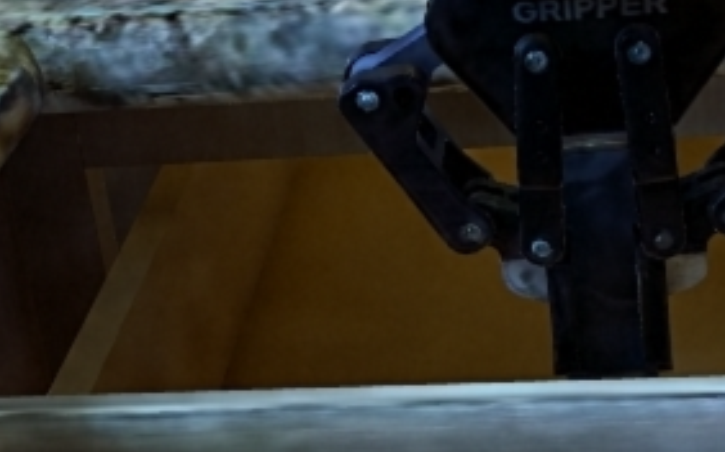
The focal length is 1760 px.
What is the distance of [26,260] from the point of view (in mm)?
633

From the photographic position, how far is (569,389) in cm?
43.8

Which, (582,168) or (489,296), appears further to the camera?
(489,296)

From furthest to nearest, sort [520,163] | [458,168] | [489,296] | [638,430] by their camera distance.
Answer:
1. [489,296]
2. [458,168]
3. [520,163]
4. [638,430]

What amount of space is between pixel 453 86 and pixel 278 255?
0.790 ft

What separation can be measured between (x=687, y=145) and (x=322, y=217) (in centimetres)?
17.7

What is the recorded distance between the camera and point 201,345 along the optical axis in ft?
2.134

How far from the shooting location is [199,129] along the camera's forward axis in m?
0.602

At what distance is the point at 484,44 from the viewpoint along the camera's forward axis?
1.473ft

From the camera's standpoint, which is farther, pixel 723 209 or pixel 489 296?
pixel 489 296

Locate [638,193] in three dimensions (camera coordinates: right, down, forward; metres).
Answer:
(0.073, -0.008, 0.461)

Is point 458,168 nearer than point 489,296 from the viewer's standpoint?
Yes

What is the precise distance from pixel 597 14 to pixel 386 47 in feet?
0.194

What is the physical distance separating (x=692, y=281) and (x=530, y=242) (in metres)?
0.047

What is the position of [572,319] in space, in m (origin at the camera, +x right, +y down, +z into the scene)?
(0.058, 0.026, 0.486)

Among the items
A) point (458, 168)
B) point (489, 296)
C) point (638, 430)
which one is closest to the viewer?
point (638, 430)

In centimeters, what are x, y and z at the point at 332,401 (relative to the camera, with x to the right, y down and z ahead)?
(-0.7, 4.5, 44.5)

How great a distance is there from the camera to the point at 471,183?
0.487 m

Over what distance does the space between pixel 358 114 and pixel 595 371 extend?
98mm

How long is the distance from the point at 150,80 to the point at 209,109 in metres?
0.047

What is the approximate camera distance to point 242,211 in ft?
2.398

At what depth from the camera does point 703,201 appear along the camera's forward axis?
0.468 metres

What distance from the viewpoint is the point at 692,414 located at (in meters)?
0.426
